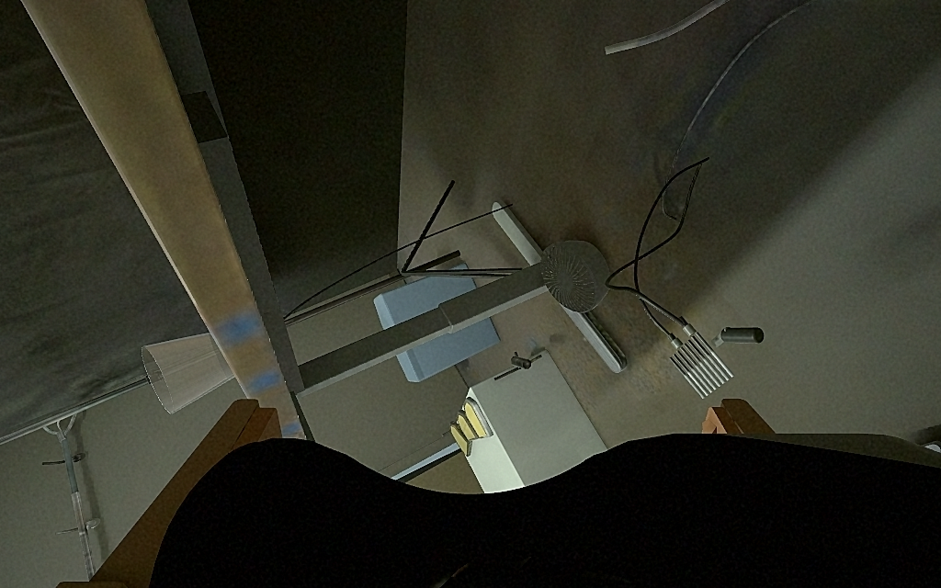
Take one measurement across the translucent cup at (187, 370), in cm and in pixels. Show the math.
Real span ≈ 8.1 cm
Opposite edges: (170, 340), (202, 396)
Span in the image = √((202 − 170)² + (396 − 340)²) = 64 px
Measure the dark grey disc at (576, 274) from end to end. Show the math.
Real span ≈ 20.1 cm
Opposite edges: (556, 241), (596, 306)
Span in the image = √((596 − 556)² + (306 − 241)²) = 76 px
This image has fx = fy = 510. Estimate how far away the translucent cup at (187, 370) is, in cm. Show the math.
Depth = focal length × real span / span in the image = 510 × 8.1 / 64 = 64.5 cm
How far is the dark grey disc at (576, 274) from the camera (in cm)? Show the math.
Depth = focal length × real span / span in the image = 510 × 20.1 / 76 = 134.9 cm
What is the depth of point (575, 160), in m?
1.30
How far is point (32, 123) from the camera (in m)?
0.80
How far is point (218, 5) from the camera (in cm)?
82.5
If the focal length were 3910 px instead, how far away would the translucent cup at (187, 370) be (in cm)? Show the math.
Depth = focal length × real span / span in the image = 3910 × 8.1 / 64 = 494.9 cm
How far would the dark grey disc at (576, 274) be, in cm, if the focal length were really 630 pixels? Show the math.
Depth = focal length × real span / span in the image = 630 × 20.1 / 76 = 166.6 cm
